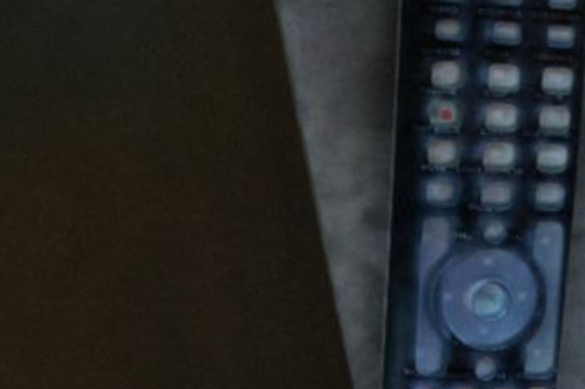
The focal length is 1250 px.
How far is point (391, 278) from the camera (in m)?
0.316
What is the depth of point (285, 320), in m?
0.907
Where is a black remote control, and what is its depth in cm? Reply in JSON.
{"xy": [504, 255], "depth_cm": 31.3}
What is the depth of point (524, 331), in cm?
31.7
